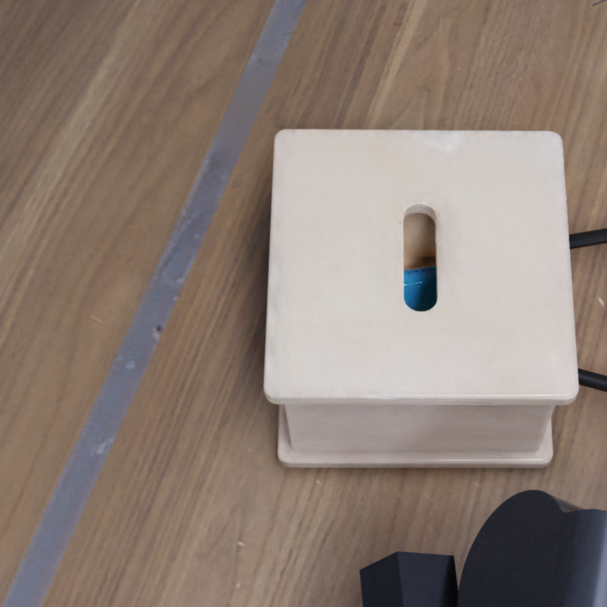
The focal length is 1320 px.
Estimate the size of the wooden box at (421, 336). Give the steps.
Physical span ≈ 18.2 cm
Endpoints: (421, 130), (421, 467)
Apparent span = 467 - 130 = 337 px
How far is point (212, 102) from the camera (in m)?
0.82
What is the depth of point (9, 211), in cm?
78.7
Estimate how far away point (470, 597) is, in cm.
44.2
